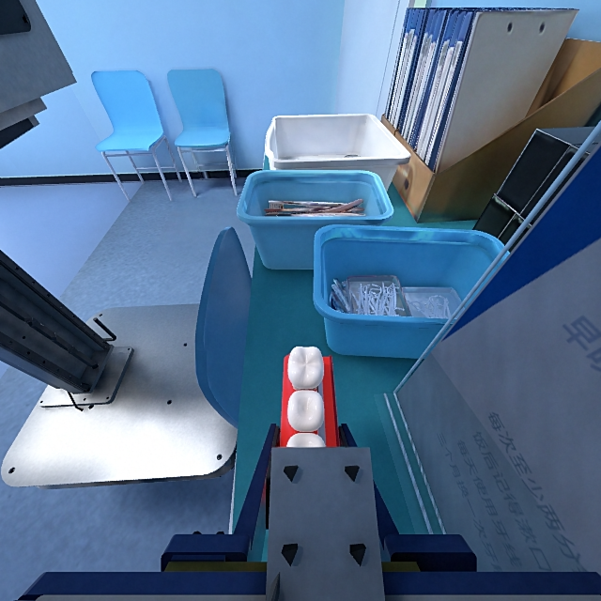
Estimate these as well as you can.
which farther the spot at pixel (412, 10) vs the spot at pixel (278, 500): The spot at pixel (412, 10)
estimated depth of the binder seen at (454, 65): 41.5 centimetres
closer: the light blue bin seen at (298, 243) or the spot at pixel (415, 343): The spot at pixel (415, 343)
